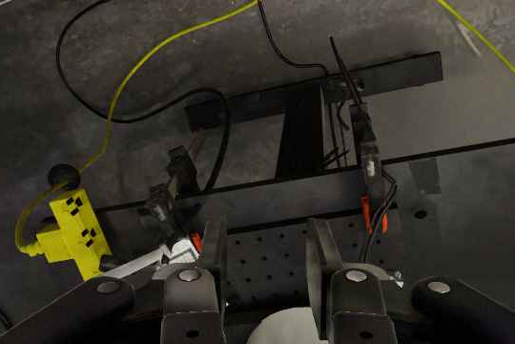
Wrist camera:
Query: Should the end effector go left or right so it's aligned with point (238, 217)?
[A] left [B] right
Result: A
Query: Measure how far point (269, 342) sits above or below the gripper's centerline in the wrist view.
[A] down: 0.262 m [B] up: 0.262 m
Result: A
Query: Estimate how far point (113, 270) sits to the left or right of the gripper tips.
[A] left: 0.139 m [B] right: 0.139 m
Result: A
Query: If the gripper were to line up with point (269, 342), would it shift left or right?
[A] left [B] right
Result: B
